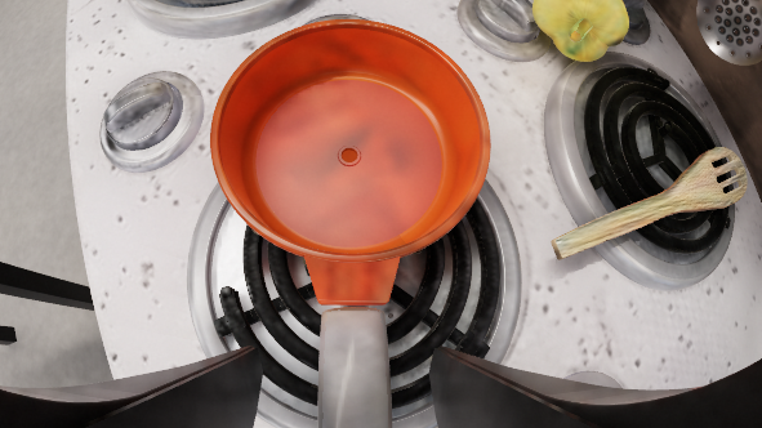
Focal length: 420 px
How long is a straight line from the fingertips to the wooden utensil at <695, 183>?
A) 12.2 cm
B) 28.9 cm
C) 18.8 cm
C
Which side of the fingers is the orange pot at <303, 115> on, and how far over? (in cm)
1.7 cm left
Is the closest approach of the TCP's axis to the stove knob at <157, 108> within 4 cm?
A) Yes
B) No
B
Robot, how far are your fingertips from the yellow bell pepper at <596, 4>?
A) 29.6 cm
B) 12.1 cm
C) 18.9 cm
C
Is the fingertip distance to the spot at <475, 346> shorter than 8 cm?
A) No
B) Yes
B
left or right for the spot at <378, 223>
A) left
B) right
B
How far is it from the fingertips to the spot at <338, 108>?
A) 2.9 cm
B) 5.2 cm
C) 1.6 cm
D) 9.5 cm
D
